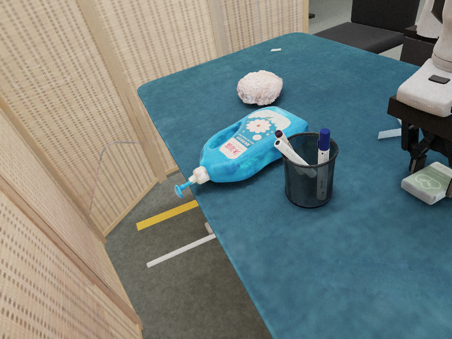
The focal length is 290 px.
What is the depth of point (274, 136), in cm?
56.4
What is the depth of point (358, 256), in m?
0.412
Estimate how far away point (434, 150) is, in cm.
43.5
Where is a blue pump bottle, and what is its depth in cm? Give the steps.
Position in the image: (231, 152)
Edges: (174, 189), (298, 117)
Size in the image = sqrt((298 - 174)**2 + (189 - 117)**2) = 143 px
Real size ~ 29.2 cm
Depth = focal length * real size / size in the image = 290 * 29.2 / 143 = 59.2 cm
